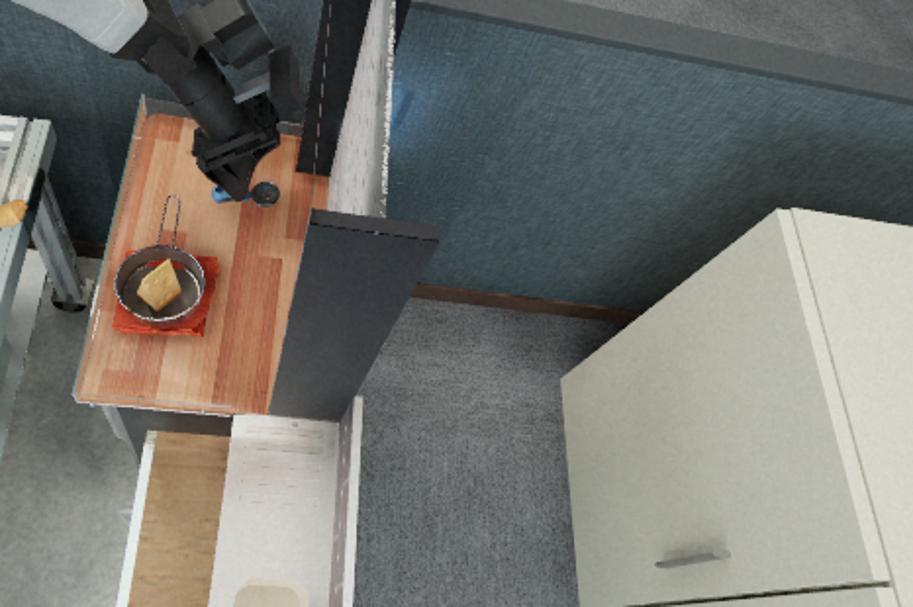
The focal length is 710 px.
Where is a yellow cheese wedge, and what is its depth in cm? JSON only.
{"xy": [161, 290], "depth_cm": 81.4}
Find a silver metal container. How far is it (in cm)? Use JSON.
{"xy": [173, 316], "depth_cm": 80.0}
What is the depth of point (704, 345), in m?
1.03
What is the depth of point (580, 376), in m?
1.41
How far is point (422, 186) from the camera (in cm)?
120.7
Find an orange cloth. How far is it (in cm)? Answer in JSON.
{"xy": [192, 322], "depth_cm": 82.4}
